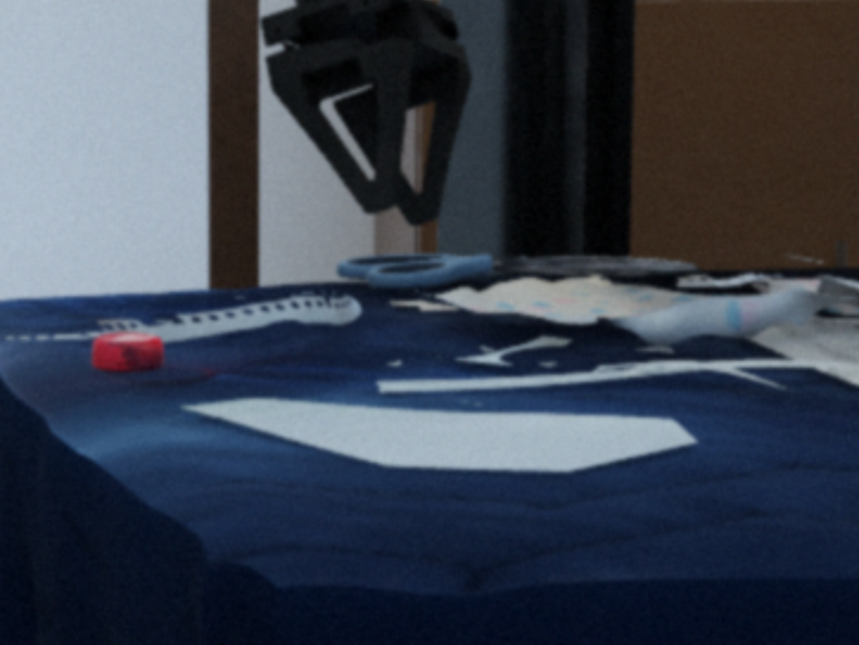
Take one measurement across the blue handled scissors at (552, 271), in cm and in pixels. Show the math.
Real span ≈ 22.0 cm
Opposite edges: (337, 271), (697, 271)
Span in the image = 697 − 337 = 360 px
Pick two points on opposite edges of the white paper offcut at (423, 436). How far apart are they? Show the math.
Real span ≈ 18.3 cm
Opposite edges: (251, 428), (668, 449)
Span in the image = √((668 − 251)² + (449 − 428)²) = 418 px
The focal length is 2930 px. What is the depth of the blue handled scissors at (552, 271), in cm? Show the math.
Distance = focal length × real span ÷ span in the image = 2930 × 22.0 ÷ 360 = 179.1 cm
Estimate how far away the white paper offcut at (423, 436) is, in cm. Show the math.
Distance = focal length × real span ÷ span in the image = 2930 × 18.3 ÷ 418 = 128.3 cm
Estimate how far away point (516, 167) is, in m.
2.007
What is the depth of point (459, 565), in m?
1.086
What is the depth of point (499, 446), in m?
1.270
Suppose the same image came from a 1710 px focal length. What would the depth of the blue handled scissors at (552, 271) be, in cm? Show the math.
Distance = focal length × real span ÷ span in the image = 1710 × 22.0 ÷ 360 = 104.5 cm
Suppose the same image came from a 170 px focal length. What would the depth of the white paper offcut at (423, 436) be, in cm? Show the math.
Distance = focal length × real span ÷ span in the image = 170 × 18.3 ÷ 418 = 7.4 cm
